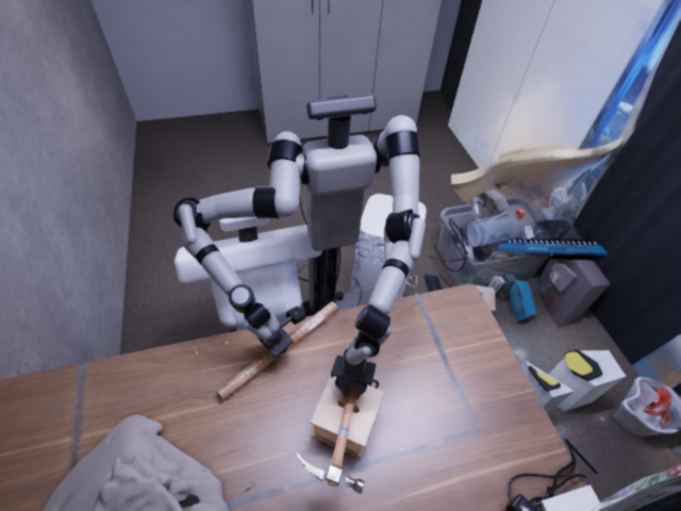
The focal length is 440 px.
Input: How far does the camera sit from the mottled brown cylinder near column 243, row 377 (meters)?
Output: 1.24 metres
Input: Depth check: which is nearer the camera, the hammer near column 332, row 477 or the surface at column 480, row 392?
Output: The hammer near column 332, row 477
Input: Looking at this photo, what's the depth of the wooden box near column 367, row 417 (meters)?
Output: 1.10 metres
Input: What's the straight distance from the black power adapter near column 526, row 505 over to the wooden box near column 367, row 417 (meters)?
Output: 0.42 metres
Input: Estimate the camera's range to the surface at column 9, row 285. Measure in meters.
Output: 1.37 metres
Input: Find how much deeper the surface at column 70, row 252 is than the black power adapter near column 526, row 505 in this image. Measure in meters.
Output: 0.81 metres
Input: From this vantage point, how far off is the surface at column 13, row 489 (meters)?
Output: 1.07 metres
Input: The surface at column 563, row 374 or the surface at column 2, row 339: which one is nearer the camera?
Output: The surface at column 2, row 339
